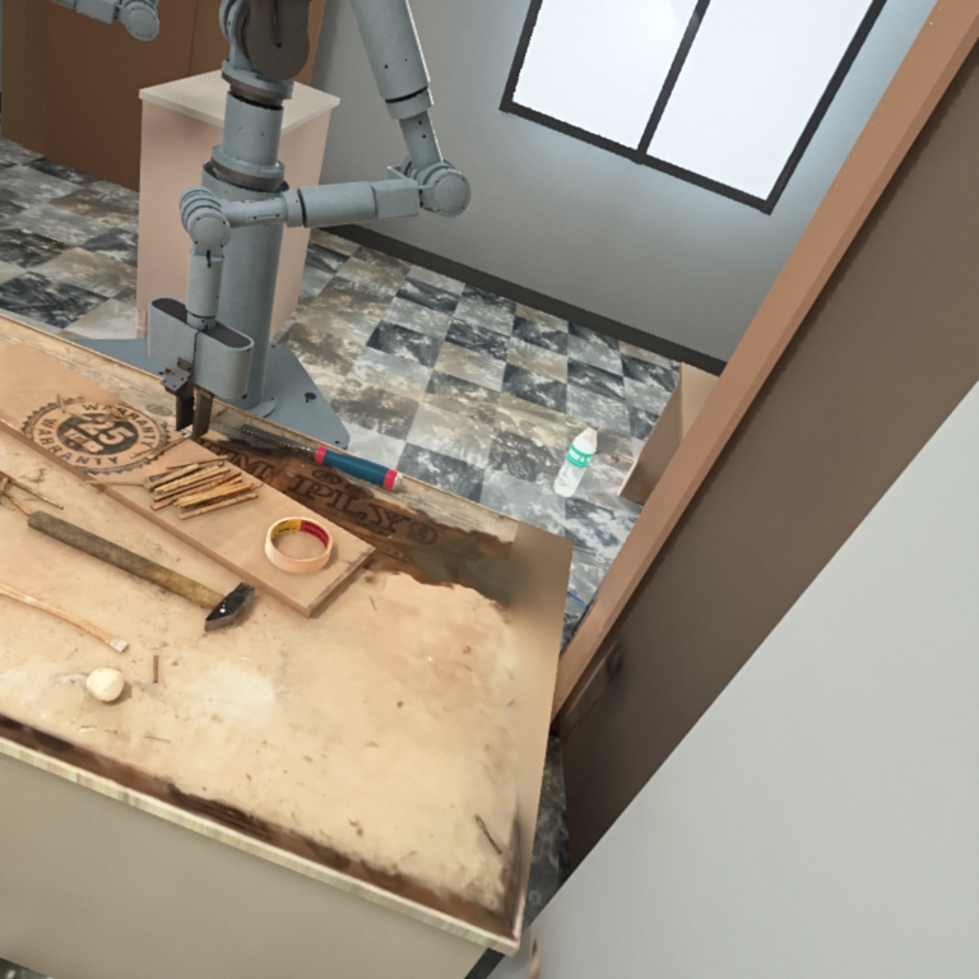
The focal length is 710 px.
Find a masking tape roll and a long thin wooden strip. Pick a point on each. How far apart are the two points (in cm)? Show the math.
Masking tape roll: pixel (279, 560), depth ≈ 94.0 cm
Long thin wooden strip: pixel (114, 641), depth ≈ 80.1 cm
Gap across the image ≈ 16.5 cm
Depth gap = 94.0 − 80.1 = 13.9 cm
Straight-line distance = √(gap across the image² + depth gap²) = √(16.5² + 13.9²) = 21.6 cm
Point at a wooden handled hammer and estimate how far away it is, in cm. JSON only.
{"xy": [125, 557], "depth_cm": 87.9}
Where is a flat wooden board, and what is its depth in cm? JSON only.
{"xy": [21, 374], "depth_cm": 108.7}
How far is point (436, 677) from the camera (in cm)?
91.2
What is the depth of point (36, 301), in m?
2.350
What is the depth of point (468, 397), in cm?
277.4
